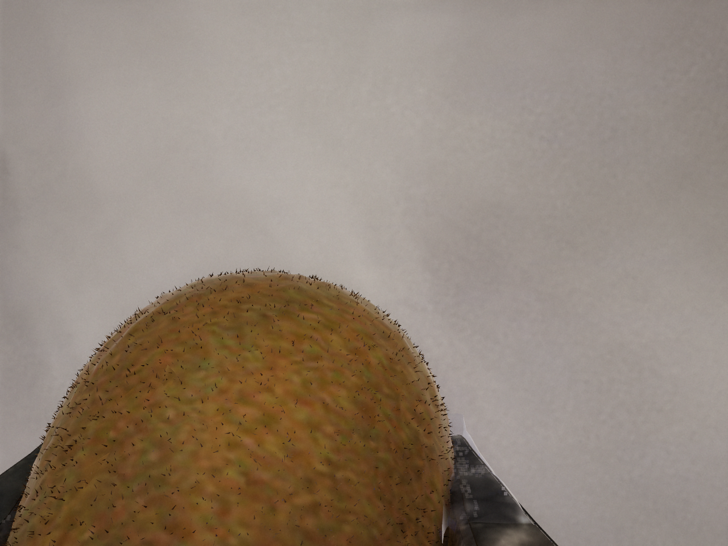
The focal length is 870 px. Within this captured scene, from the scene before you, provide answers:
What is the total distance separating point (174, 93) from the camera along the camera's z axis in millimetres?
185

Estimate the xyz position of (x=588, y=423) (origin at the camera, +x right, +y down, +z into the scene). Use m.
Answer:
(0.047, 0.031, 0.181)

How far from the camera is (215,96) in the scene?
7.24 inches

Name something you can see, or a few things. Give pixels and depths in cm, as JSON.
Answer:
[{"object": "brown kiwi", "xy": [248, 422], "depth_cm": 8.5}]

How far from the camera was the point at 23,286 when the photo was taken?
0.189 metres

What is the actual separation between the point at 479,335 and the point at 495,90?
0.166ft

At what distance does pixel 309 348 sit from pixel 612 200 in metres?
0.105

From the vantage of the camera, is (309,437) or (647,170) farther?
(647,170)

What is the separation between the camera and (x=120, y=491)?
0.082m

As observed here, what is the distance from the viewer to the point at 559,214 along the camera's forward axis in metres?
0.180

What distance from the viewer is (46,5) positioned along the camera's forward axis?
0.610ft

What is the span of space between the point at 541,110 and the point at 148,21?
8.4 centimetres

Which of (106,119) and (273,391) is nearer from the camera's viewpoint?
(273,391)

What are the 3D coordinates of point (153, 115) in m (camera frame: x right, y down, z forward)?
(-0.045, -0.034, 0.185)

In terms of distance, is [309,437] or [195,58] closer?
[309,437]

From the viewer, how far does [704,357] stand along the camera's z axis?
17.9cm

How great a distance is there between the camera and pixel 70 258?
0.188 metres

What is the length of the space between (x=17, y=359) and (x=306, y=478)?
12.7 cm
